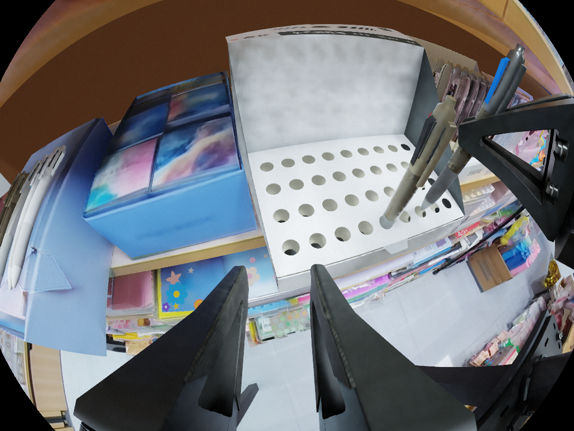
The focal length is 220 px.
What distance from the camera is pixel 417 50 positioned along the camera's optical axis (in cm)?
13.8

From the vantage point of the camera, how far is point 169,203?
0.440 feet

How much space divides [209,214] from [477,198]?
0.446 m

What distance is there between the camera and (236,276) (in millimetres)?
79

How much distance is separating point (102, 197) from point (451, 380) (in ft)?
1.518

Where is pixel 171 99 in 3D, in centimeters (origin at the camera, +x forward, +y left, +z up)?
(20.1, 13.2, 13.2)

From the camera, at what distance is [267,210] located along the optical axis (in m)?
0.158

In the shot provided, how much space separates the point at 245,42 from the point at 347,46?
0.078 meters

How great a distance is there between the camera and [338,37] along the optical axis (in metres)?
0.123

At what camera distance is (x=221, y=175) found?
129 mm

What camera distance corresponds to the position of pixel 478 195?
29.3 centimetres

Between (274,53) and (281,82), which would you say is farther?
(281,82)

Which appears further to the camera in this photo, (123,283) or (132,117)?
(123,283)

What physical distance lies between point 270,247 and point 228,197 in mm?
45

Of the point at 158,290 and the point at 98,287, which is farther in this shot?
the point at 158,290

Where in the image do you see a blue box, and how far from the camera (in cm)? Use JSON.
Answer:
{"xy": [227, 197], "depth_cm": 14.7}

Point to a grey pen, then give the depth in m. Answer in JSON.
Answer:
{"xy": [496, 93], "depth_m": 0.061}

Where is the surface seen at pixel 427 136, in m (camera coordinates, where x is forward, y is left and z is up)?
(0.079, -0.063, 0.035)

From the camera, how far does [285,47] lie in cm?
12.2
